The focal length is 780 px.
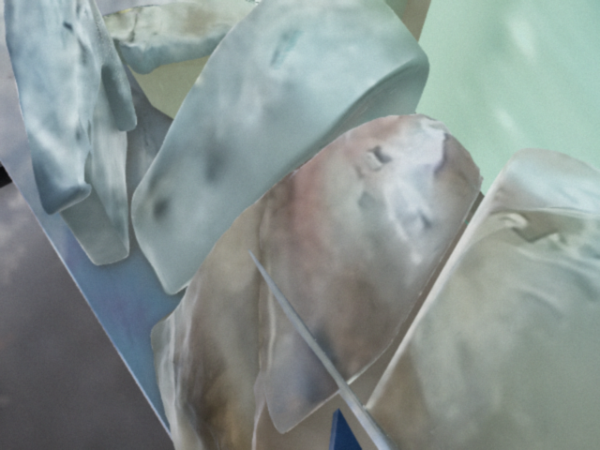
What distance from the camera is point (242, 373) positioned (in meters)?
0.729

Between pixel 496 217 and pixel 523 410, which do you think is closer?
pixel 523 410

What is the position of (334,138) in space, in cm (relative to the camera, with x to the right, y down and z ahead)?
(3.4, -8.7, 78.5)

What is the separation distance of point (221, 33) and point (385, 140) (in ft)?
0.911

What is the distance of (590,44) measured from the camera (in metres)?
0.619

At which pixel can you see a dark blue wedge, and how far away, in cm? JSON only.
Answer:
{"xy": [347, 440], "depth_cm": 62.8}

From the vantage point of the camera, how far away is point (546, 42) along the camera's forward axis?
0.665 meters

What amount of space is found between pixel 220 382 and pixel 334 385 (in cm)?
15.2

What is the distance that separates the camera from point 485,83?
783 mm

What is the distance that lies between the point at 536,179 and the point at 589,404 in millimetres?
207

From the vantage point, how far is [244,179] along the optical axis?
31.35 inches

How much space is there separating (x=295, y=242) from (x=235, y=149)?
14.5 centimetres

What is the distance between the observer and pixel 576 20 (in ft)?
2.026

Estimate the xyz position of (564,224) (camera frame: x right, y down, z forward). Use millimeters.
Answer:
(203, 0, 599)

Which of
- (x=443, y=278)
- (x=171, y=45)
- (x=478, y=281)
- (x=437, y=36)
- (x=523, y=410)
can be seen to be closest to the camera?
(x=523, y=410)

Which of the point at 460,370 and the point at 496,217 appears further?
the point at 496,217

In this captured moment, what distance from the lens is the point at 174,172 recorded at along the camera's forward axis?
840 millimetres

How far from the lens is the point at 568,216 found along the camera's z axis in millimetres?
608
